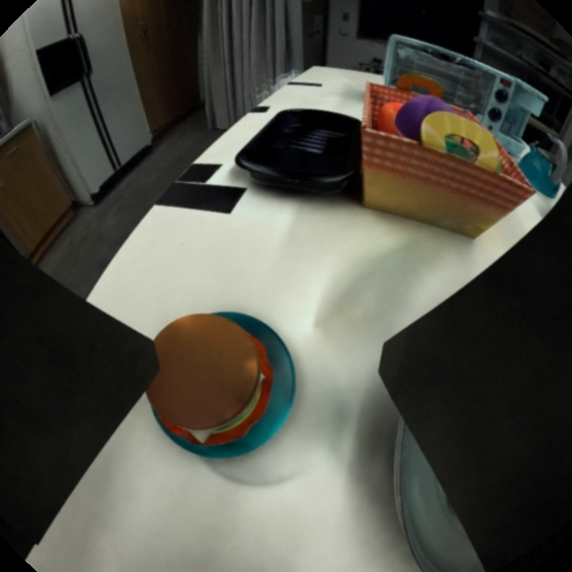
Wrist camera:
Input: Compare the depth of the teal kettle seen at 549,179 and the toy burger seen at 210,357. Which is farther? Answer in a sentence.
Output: In terms of distance to the camera, between the teal kettle seen at 549,179 and the toy burger seen at 210,357 the larger belongs to the teal kettle.
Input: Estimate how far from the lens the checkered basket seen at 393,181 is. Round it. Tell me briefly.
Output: The checkered basket seen at 393,181 sits 9in from the camera.
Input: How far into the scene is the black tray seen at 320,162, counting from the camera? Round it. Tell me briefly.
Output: The depth of the black tray seen at 320,162 is 13in.
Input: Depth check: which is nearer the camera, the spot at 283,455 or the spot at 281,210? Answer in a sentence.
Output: Out of the spot at 283,455 and the spot at 281,210, closest to the camera is the spot at 283,455.
